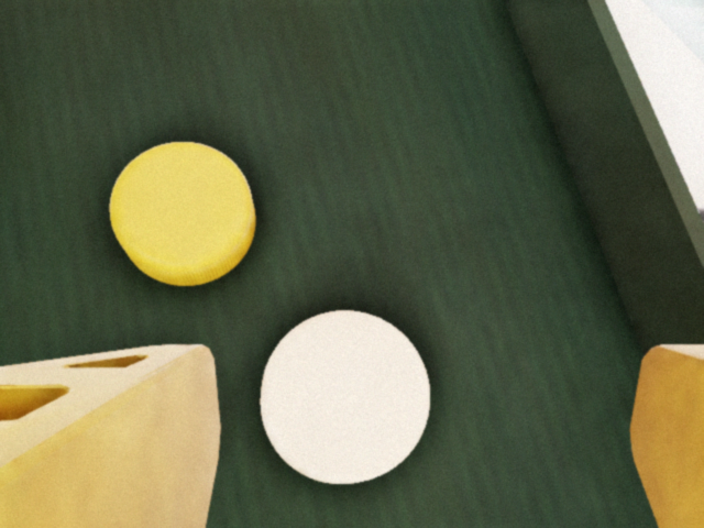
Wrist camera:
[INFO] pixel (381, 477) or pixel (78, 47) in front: pixel (381, 477)
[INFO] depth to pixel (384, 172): 0.158 m
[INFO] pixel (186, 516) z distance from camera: 0.061 m
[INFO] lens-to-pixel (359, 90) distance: 0.163 m
